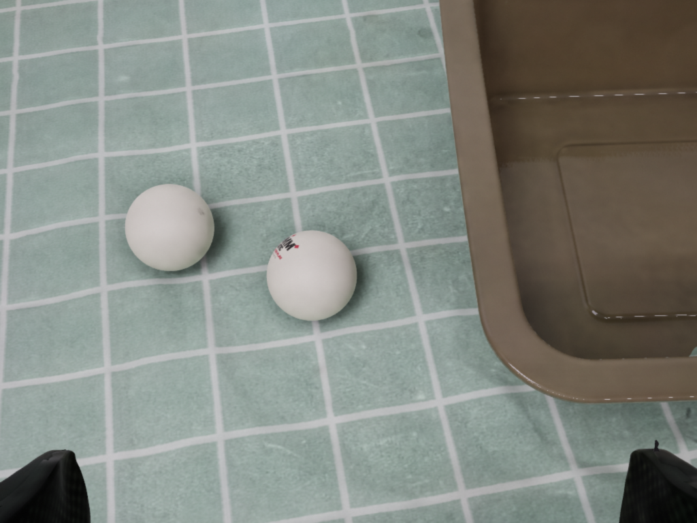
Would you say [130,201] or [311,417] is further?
[130,201]

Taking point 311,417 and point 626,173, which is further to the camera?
point 626,173

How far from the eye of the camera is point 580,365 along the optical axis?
246mm

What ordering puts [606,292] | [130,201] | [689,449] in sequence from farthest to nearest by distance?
[130,201]
[606,292]
[689,449]

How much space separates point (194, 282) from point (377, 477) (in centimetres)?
12.5

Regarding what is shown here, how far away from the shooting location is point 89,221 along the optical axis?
14.83 inches

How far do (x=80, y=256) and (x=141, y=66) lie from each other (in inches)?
4.92

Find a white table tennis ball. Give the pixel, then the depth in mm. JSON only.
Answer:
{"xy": [325, 287], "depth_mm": 324}

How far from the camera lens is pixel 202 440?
323 mm

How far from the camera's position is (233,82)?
1.390ft

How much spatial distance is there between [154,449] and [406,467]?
107 millimetres

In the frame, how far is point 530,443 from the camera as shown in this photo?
1.062 ft

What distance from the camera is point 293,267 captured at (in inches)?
12.73

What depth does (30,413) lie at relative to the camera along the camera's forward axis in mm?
332

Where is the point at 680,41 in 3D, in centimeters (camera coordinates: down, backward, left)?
(-11.2, -39.1, -16.9)

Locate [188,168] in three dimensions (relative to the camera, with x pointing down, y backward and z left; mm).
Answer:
(-48, -396, 82)

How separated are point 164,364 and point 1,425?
72mm

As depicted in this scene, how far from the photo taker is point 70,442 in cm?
32.6
